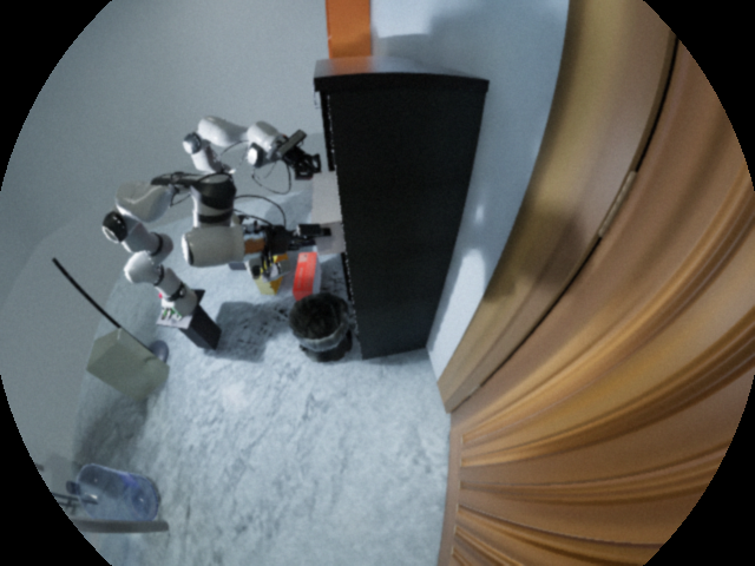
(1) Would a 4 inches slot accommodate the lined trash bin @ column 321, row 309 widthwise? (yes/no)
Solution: No
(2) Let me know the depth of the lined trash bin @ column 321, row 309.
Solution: It's 51 inches away.
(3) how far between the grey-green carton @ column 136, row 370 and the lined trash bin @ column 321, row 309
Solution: roughly 44 inches
